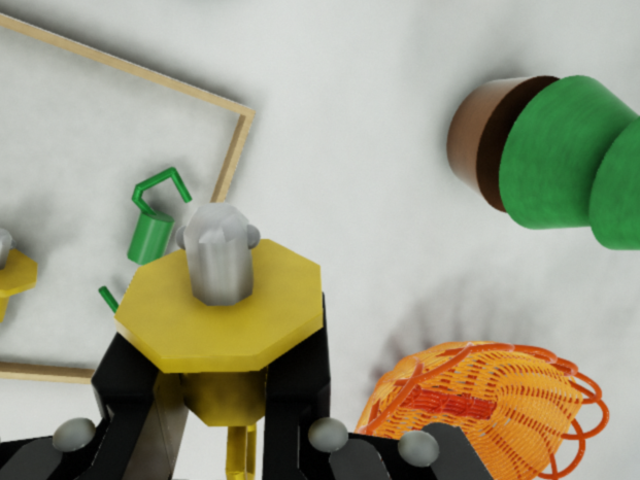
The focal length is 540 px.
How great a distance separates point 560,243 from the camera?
12.51 inches

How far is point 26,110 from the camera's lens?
17.1cm

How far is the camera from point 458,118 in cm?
24.4

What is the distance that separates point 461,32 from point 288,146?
93mm

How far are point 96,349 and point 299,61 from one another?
13.7 centimetres

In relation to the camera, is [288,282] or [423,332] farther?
[423,332]

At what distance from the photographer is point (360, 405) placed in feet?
0.970

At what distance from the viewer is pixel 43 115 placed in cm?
17.4

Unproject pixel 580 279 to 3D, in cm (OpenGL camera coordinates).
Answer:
(16.5, -2.5, -34.0)

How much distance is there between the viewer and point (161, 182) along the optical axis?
0.649ft

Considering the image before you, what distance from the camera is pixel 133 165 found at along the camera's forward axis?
0.628ft

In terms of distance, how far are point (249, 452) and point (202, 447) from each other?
0.590 feet

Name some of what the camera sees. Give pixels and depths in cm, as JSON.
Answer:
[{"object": "orange basket", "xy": [509, 460], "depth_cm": 34.8}, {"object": "hook", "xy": [157, 223], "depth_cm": 19.0}, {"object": "cap", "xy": [213, 289], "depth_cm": 7.0}]

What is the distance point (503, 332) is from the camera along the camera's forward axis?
32.6 cm

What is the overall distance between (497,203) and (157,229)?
14.8 cm

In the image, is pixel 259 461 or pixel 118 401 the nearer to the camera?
pixel 118 401

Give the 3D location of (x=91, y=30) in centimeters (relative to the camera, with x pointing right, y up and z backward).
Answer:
(-7.4, 6.8, -17.6)

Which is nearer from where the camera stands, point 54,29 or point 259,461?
point 54,29
